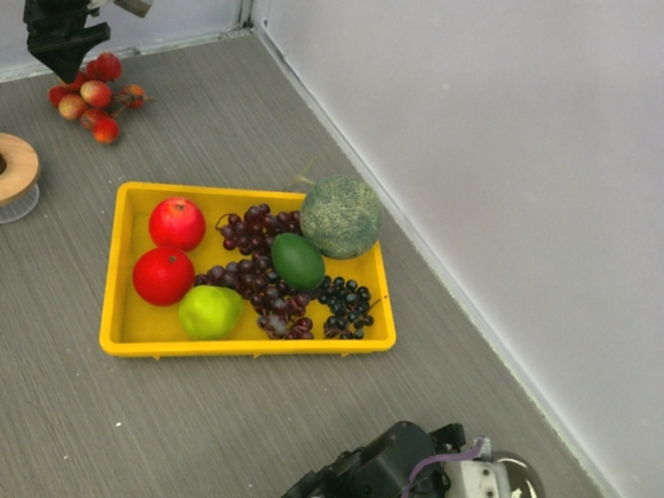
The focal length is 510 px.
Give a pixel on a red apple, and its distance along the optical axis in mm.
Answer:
(175, 226), 688 mm

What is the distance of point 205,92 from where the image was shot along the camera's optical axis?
0.926m

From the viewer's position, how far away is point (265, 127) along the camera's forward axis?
3.018 ft

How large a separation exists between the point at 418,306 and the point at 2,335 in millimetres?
573

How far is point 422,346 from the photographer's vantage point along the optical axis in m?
0.775

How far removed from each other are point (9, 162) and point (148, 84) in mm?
300

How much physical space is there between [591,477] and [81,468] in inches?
27.41

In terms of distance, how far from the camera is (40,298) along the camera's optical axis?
2.183ft

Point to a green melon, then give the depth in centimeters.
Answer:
(335, 222), 69.0 centimeters

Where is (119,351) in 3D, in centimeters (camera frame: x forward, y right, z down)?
(59.6, -24.7, 11.9)

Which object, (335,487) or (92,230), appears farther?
(92,230)

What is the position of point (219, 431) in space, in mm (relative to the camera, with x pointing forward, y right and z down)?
(639, -141, 228)

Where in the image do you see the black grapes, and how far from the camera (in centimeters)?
[349,298], 72.6 centimeters

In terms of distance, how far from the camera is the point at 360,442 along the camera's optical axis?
0.678m

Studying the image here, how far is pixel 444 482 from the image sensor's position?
0.559 meters

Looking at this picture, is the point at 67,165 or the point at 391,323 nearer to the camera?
the point at 391,323

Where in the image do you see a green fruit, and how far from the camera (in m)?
[207, 317], 0.640 m

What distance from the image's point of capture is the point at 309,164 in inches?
31.88

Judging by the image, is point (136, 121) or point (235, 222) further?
point (136, 121)

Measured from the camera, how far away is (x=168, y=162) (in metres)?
0.827

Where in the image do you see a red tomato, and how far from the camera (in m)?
(159, 273), 0.646 m

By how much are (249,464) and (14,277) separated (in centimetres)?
39.1
